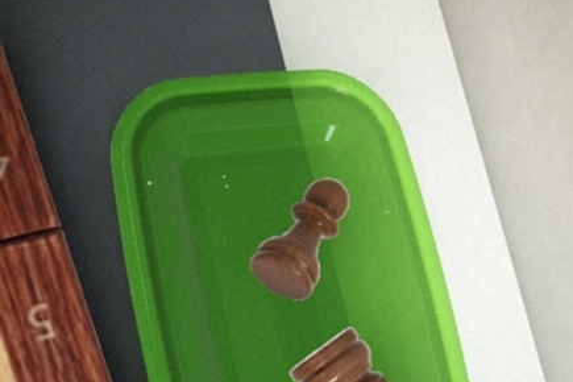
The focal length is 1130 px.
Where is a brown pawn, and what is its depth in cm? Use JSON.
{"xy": [298, 273], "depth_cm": 24.8}
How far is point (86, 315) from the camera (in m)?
0.22
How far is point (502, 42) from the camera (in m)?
0.28
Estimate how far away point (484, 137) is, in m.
0.29
